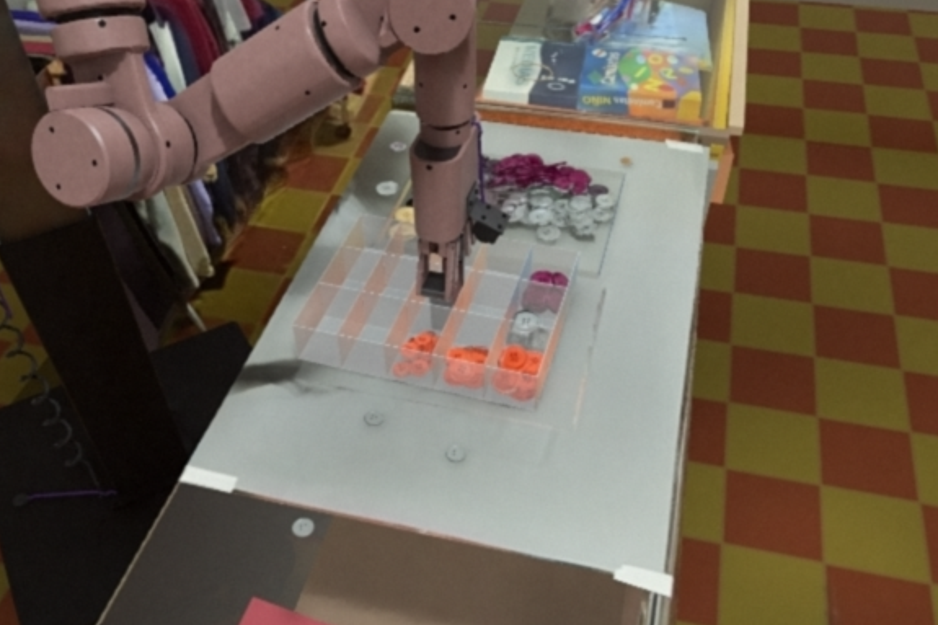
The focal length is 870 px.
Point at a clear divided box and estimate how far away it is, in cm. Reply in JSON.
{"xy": [359, 317], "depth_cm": 84.7}
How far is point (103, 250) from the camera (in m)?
1.242
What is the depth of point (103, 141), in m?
0.584
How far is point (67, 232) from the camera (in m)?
1.195
